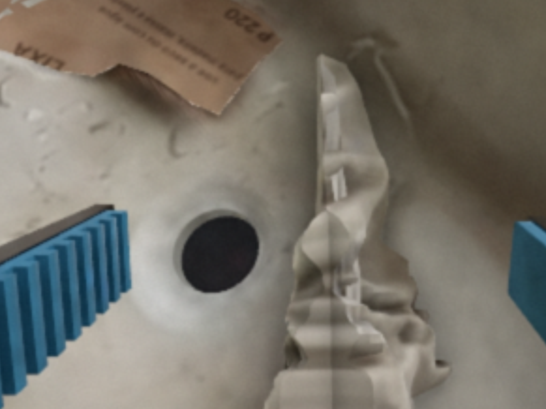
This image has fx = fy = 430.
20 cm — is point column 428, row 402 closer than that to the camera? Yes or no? yes
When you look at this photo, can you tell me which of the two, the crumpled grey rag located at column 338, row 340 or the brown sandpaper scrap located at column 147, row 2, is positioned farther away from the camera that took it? brown sandpaper scrap
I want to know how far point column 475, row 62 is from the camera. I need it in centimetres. 14.5
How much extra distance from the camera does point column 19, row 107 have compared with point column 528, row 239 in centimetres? 15.5
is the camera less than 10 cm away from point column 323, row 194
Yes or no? no
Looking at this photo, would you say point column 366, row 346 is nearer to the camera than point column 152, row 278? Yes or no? yes
